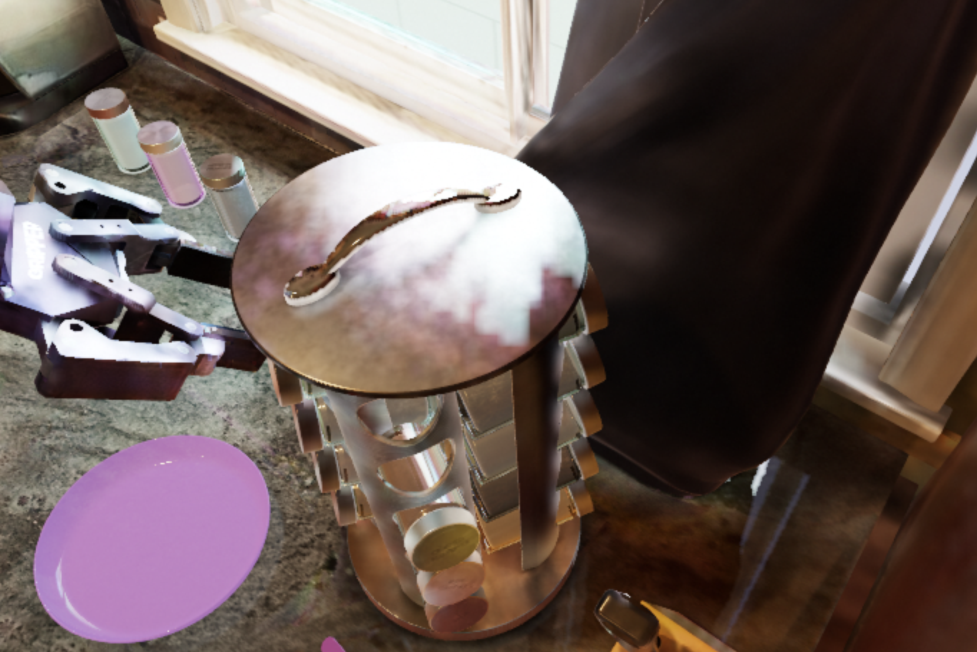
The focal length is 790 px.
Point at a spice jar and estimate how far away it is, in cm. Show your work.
Pixel: (449, 545)
Endpoints: (405, 547), (474, 519)
Apparent size = sqrt((474 - 405)**2 + (547 - 519)**2) = 74 px
Real size ~ 4.3 cm
Distance from the camera = focal length * real size / apparent size = 790 * 4.3 / 74 = 45.9 cm
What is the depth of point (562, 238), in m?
0.422
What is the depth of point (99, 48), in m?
1.058
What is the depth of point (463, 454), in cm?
49.2
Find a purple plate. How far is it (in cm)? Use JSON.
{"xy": [189, 520], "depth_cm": 68.2}
